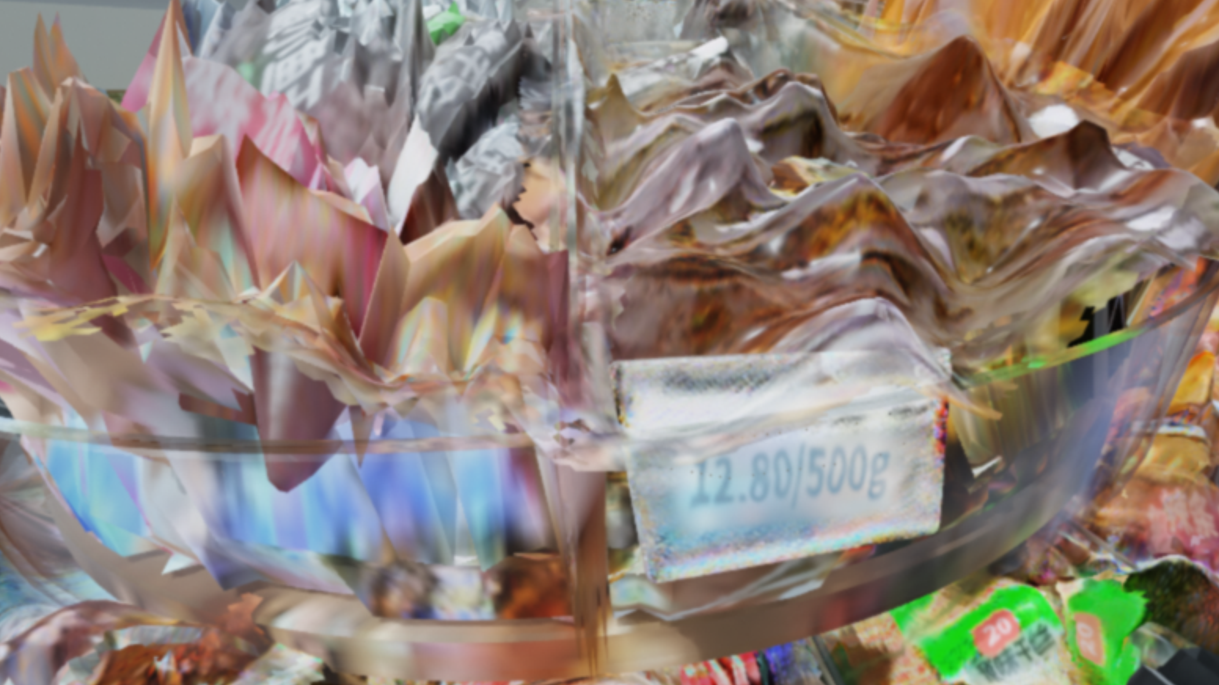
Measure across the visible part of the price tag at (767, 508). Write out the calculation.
Actual span ≈ 7.8 cm
Opposite edges: (636, 527), (942, 483)
Span in the image = √((942 − 636)² + (527 − 483)²) = 309 px
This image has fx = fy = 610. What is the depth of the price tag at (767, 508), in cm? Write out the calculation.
Depth = focal length × actual span / span in the image = 610 × 7.8 / 309 = 15.4 cm
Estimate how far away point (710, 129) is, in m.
0.18
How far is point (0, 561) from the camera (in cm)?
30.0
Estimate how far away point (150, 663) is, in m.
0.19
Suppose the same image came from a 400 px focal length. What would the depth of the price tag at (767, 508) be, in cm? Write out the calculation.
Depth = focal length × actual span / span in the image = 400 × 7.8 / 309 = 10.1 cm
